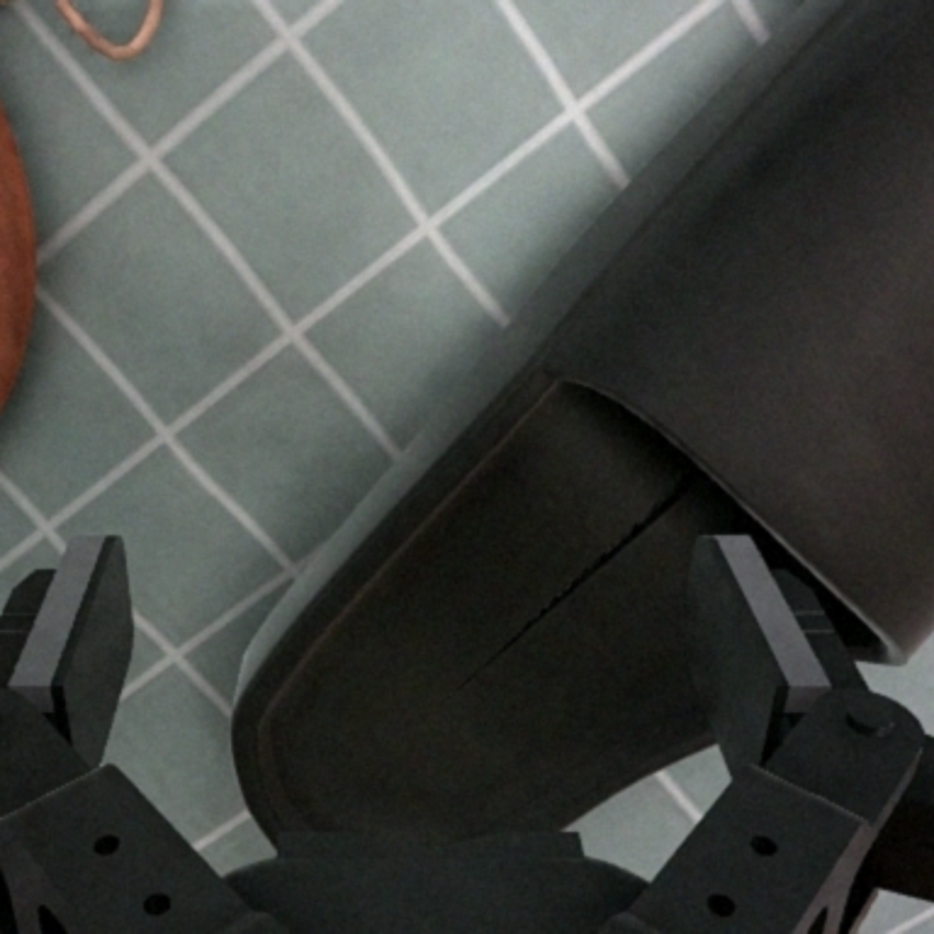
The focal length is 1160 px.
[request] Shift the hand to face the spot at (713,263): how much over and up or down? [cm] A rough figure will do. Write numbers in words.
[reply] Five centimetres to the right / three centimetres up
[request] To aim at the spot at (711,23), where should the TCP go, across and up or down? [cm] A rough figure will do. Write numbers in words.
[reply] Six centimetres to the right / seven centimetres up
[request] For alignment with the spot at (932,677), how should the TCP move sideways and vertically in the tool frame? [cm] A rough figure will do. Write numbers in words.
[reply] Fourteen centimetres to the right / nine centimetres down
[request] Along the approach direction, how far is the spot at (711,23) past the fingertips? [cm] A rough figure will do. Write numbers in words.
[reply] Ten centimetres
